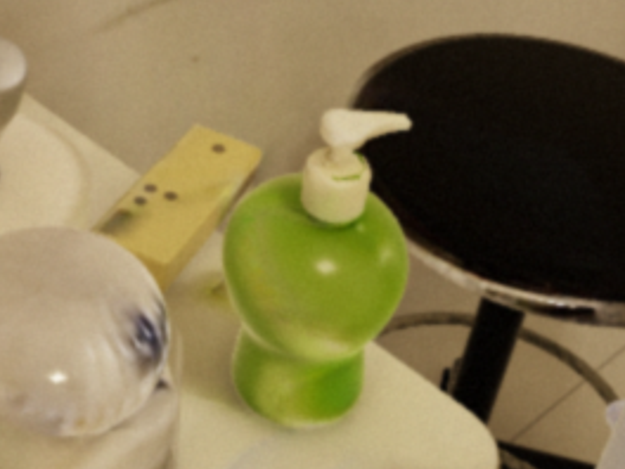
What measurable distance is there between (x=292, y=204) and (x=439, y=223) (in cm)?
69.8

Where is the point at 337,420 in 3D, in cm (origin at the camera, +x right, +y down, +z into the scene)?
(1.1, 8.5, 78.0)

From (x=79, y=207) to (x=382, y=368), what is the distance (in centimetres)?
16.2

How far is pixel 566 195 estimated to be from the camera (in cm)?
147.2

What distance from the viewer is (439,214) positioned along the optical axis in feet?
4.677

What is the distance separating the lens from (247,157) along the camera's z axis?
2.892ft

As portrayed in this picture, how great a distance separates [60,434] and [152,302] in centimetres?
7.0

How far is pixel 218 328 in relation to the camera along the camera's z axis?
0.814m

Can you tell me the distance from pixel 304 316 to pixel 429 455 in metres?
0.106

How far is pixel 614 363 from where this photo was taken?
2127mm

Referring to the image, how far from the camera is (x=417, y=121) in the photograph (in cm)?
152.0

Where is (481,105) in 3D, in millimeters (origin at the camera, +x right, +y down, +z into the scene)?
(154, -117, 1555)

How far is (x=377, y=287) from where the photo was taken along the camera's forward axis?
0.724 m

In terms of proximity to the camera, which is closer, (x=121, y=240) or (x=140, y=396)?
(x=140, y=396)

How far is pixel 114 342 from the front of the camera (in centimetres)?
65.4
